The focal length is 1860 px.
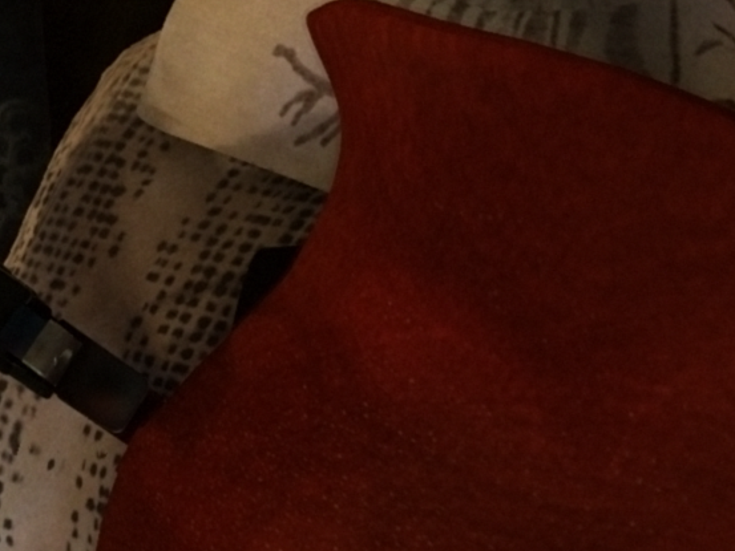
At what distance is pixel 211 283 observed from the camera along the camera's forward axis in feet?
2.316

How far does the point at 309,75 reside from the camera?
2.370ft

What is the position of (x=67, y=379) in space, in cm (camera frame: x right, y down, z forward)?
(-9.9, 3.4, 61.1)

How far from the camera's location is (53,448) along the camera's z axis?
72.6 cm

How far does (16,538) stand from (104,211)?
13.9cm

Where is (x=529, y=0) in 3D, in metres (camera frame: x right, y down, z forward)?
(0.053, -0.091, 0.626)

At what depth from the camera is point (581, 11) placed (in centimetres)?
61.7

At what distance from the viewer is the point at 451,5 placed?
2.156 feet

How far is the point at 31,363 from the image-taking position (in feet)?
1.966

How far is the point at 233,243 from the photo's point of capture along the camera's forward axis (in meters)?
0.712

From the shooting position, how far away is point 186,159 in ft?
2.489

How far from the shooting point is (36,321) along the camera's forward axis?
602mm

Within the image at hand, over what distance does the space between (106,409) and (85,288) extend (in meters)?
0.145

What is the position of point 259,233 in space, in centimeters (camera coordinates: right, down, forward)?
(-4.1, -1.6, 70.9)
